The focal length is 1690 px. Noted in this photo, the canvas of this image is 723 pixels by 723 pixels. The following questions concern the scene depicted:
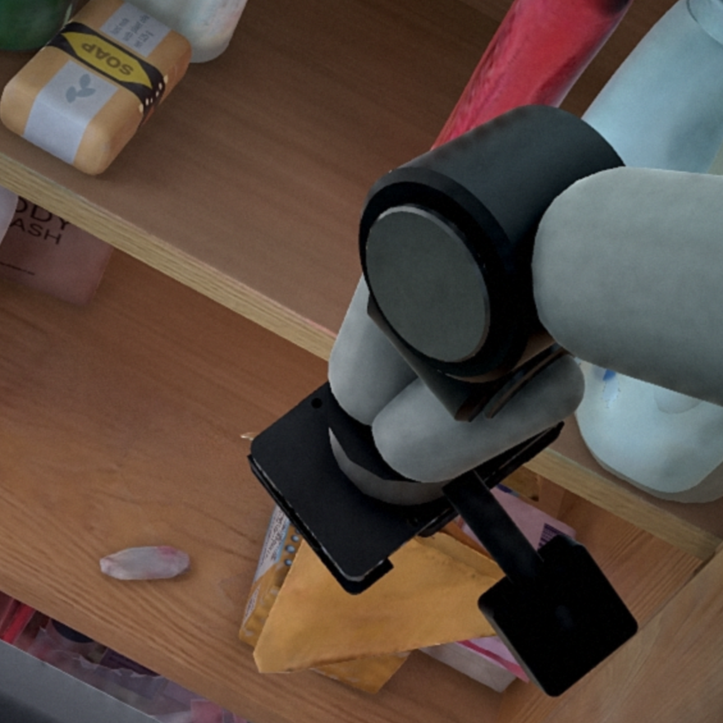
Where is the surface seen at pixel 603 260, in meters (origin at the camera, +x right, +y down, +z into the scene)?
(0.060, -0.025, 0.418)

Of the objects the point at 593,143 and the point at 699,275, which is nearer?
the point at 699,275

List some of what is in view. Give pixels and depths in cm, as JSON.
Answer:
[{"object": "small tan soap bar", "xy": [92, 74], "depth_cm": 74.7}]

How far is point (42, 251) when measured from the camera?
1041 mm

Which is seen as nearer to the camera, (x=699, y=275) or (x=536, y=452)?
(x=699, y=275)

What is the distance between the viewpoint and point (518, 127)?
46.6cm

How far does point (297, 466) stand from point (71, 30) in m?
0.257

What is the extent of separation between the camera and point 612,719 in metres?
0.779

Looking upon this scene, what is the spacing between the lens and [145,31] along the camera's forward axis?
2.556 feet

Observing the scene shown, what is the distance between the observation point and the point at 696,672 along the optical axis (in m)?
0.711

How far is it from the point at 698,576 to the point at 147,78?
0.333 meters

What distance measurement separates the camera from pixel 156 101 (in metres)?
0.769

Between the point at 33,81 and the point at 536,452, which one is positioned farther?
the point at 33,81

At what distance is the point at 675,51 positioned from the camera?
66.8 cm

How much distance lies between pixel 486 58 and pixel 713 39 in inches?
3.88

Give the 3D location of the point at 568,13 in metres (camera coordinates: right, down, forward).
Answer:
(0.083, -0.140, 0.680)

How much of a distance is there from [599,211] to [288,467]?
0.751 feet

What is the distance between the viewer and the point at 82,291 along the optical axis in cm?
106.3
